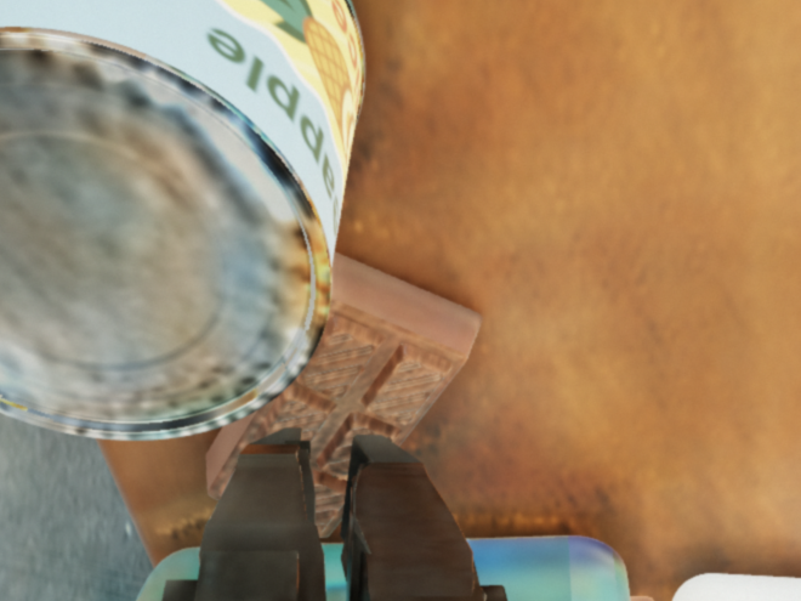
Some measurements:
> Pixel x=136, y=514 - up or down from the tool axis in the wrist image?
down
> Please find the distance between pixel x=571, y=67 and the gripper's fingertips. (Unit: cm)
7.7
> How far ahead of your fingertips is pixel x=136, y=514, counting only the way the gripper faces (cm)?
5.2
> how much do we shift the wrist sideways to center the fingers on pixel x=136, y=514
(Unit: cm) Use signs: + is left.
+4.5
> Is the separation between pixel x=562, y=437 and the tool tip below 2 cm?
no
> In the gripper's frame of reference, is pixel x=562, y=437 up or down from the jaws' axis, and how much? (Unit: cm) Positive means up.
-1.4
